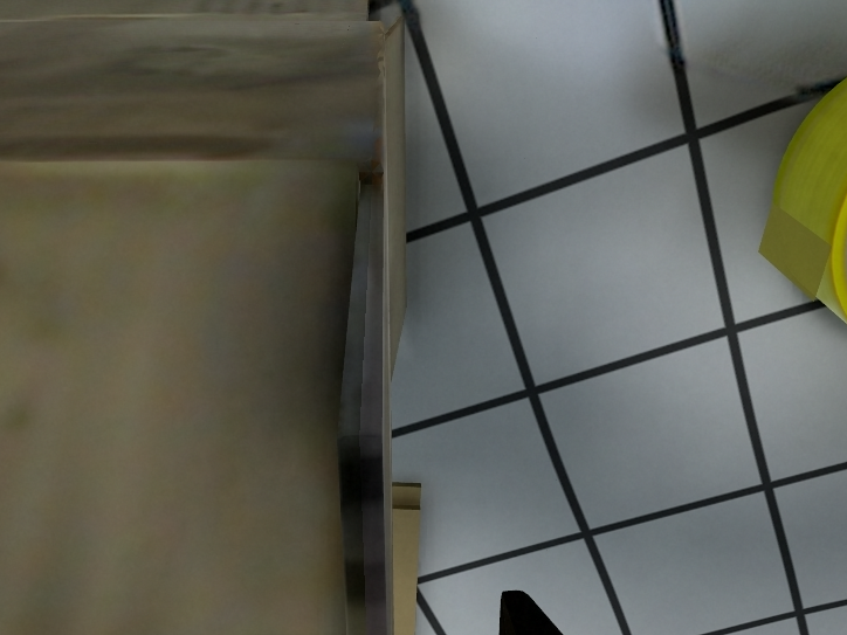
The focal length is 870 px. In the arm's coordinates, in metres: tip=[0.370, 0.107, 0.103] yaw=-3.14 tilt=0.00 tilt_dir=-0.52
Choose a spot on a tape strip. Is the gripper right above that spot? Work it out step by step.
Tape strip: pixel (797, 242)
Going straight down, the gripper lands at: (377, 600)
Offset right in the picture ≈ 0.133 m
Offset up in the picture ≈ -0.010 m (as if seen from straight overhead; perspective puts the point's pixel above the landing spot)
Picture right, in the arm's axes = (cos(yaw), sin(yaw)) = (cos(-3.14), sin(-3.14)) = (-1.000, -0.002)
Picture up, in the arm's axes = (-sin(yaw), cos(yaw)) = (0.002, -1.000)
Move = offset right * picture right + offset up * picture up = 0.133 * (-1.000, -0.002) + (-0.010) * (0.002, -1.000) = (-0.133, 0.010) m
Target = tip + move = (0.370, 0.107) + (-0.133, 0.010) = (0.237, 0.117) m
Distance to move = sqrt((-0.133)^2 + 0.010^2) = 0.133 m
Lined up (within 0.02 m)? 0.133 >= 0.02, so no
